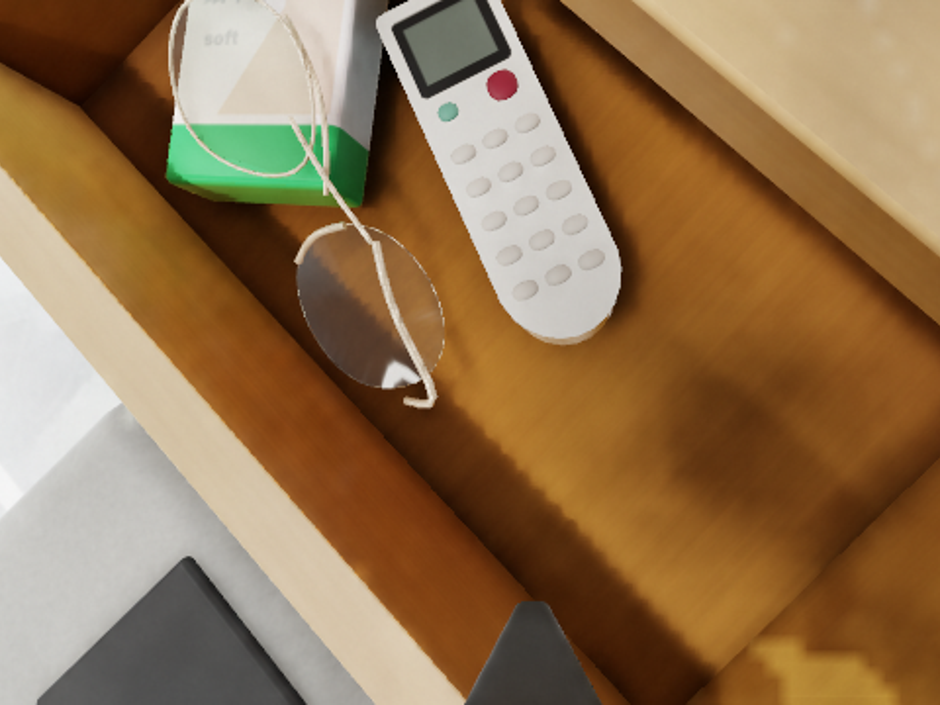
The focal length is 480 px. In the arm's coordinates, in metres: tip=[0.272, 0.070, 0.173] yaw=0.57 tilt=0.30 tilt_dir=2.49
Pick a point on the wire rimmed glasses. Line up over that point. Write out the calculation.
Wire rimmed glasses: pixel (235, 116)
Spot straight below the gripper: (559, 498)
Error right in the picture ≈ -0.101 m
Error up in the picture ≈ 0.126 m
Picture right, in the arm's axes = (cos(yaw), sin(yaw)) = (cos(0.57), sin(0.57)) = (0.842, 0.540)
Picture up, in the arm's axes = (-sin(yaw), cos(yaw)) = (-0.540, 0.842)
Move = error right × picture right + error up × picture up = -0.101 × (0.842, 0.540) + 0.126 × (-0.540, 0.842) = (-0.153, 0.052) m
Goal = tip + move = (0.272, 0.070) + (-0.153, 0.052) = (0.119, 0.122) m
Distance to move = √((-0.153)² + 0.052²) = 0.162 m
Lined up before moving (within 0.02 m)? 0.162 ≥ 0.02, so no
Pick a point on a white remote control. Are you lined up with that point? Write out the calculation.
White remote control: pixel (486, 143)
Spot straight below the gripper: (559, 498)
Error right in the picture ≈ -0.021 m
Error up in the picture ≈ 0.114 m
Picture right, in the arm's axes = (cos(yaw), sin(yaw)) = (cos(0.57), sin(0.57)) = (0.842, 0.540)
Picture up, in the arm's axes = (-sin(yaw), cos(yaw)) = (-0.540, 0.842)
Move = error right × picture right + error up × picture up = -0.021 × (0.842, 0.540) + 0.114 × (-0.540, 0.842) = (-0.079, 0.085) m
Goal = tip + move = (0.272, 0.070) + (-0.079, 0.085) = (0.193, 0.155) m
Distance to move = √((-0.079)² + 0.085²) = 0.116 m
Lined up (within 0.02 m)? 0.116 ≥ 0.02, so no
